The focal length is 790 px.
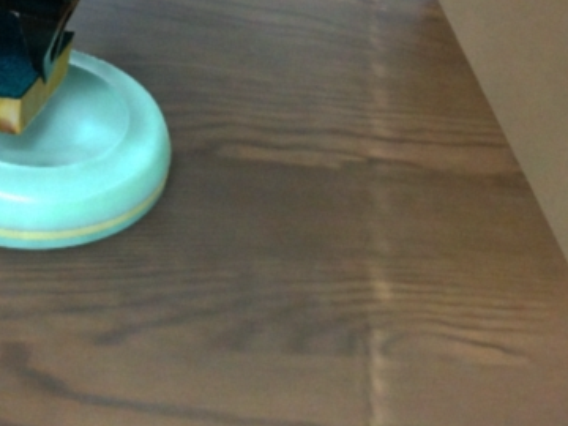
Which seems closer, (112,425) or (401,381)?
(112,425)

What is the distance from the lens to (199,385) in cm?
43.3

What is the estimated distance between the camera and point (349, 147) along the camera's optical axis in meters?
0.638

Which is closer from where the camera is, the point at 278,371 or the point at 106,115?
the point at 278,371

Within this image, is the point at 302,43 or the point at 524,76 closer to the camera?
the point at 524,76

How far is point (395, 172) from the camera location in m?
0.628

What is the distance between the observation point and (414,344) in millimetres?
496

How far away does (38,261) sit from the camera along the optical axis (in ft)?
1.542

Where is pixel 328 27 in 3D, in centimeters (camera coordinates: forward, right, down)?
(78.5, 4.4, -18.4)

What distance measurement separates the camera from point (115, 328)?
1.467ft

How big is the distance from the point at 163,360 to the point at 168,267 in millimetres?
72

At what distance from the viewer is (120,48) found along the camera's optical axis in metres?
0.665

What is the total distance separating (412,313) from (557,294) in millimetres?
121

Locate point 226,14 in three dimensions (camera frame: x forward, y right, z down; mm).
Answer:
(753, -55, -189)

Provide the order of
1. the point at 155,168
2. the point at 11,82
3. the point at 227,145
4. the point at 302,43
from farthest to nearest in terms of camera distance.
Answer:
the point at 302,43 → the point at 227,145 → the point at 155,168 → the point at 11,82

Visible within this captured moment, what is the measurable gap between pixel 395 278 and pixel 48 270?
0.226m

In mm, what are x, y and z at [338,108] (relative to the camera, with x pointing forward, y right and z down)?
(678, 46, -90)

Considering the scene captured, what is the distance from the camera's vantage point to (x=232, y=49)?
708mm

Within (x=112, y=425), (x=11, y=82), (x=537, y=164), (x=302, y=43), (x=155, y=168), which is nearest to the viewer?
(x=112, y=425)

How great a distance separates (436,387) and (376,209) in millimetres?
157

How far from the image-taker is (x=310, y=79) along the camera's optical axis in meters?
0.702

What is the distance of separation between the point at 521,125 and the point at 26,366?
46.1 centimetres

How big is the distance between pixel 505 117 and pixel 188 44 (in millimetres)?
290
